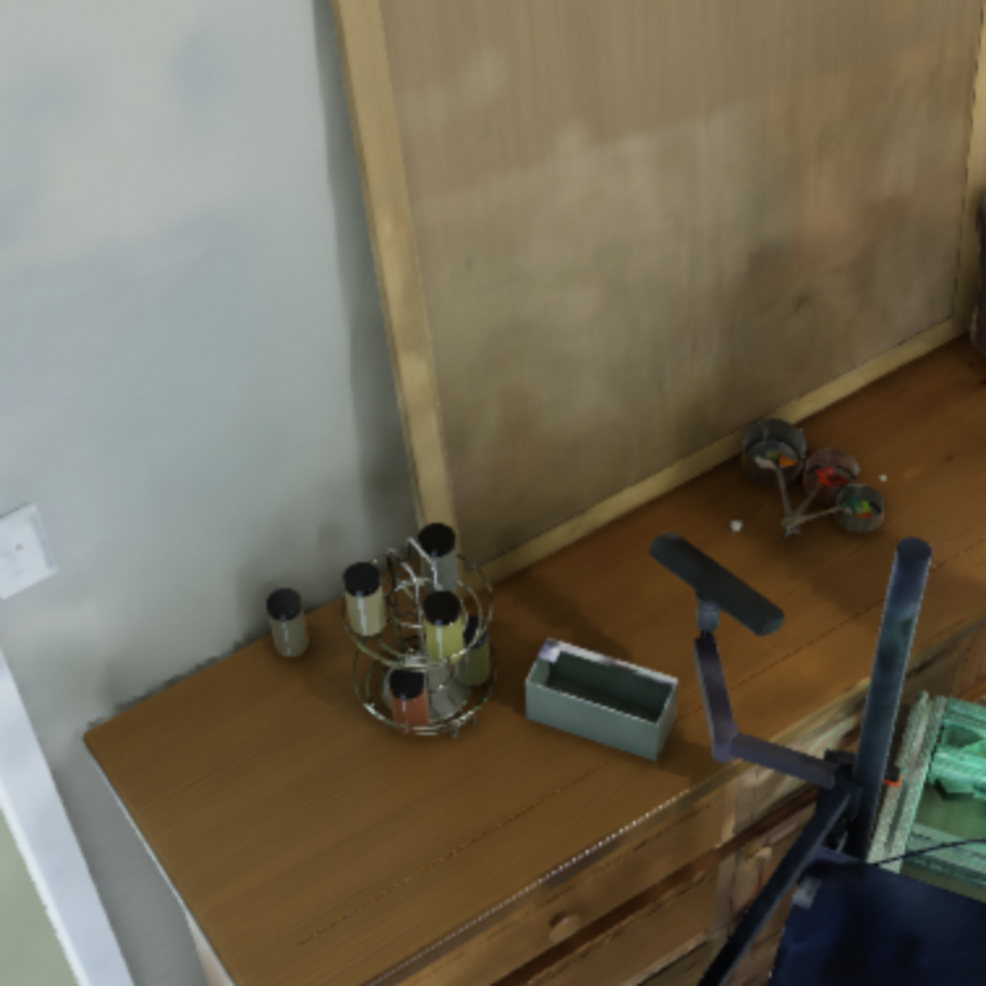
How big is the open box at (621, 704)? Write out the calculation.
Real size ≈ 18.2 cm
Edge pixels: (528, 673), (674, 722)
Size in pixels = sqrt((674 - 528)^2 + (722 - 673)^2) = 154 px
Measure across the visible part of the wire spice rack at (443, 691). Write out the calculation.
Real size ≈ 23.1 cm
Edge pixels: (414, 541), (424, 734)
Size in pixels = sqrt((424 - 414)^2 + (734 - 541)^2) = 193 px
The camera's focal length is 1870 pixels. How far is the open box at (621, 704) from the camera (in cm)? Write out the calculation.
Depth = focal length * real size / size in pixels = 1870 * 18.2 / 154 = 221.0 cm
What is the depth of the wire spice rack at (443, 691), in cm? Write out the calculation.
Depth = focal length * real size / size in pixels = 1870 * 23.1 / 193 = 223.8 cm
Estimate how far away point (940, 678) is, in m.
2.501
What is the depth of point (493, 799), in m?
2.211
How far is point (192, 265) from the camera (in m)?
1.963
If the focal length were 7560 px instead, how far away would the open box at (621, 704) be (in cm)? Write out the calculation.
Depth = focal length * real size / size in pixels = 7560 * 18.2 / 154 = 893.5 cm
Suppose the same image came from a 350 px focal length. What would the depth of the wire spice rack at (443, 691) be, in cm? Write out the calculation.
Depth = focal length * real size / size in pixels = 350 * 23.1 / 193 = 41.9 cm
